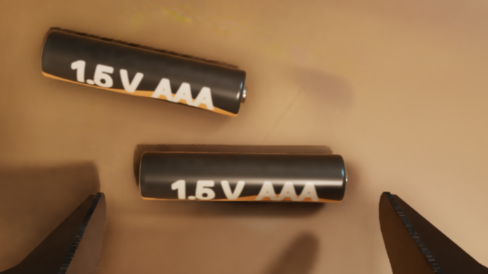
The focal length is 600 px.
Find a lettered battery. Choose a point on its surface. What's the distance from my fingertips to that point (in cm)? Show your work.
Where the fingertips would meet: pixel (242, 200), depth: about 12.2 cm
Lettered battery: pixel (330, 183), depth: about 12.6 cm
Forward = object depth - fingertip depth = 12.6 - 12.2 = 0.4 cm
Right of the fingertips: about 1.9 cm
Down from the fingertips: about -0.3 cm
Total distance = sqrt(forward^2 + right^2 + down^2) = sqrt(0.4^2 + 1.9^2 + (-0.3)^2) = 2.0 cm
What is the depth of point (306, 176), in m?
0.126
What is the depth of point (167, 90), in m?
0.127
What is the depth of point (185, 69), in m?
0.127
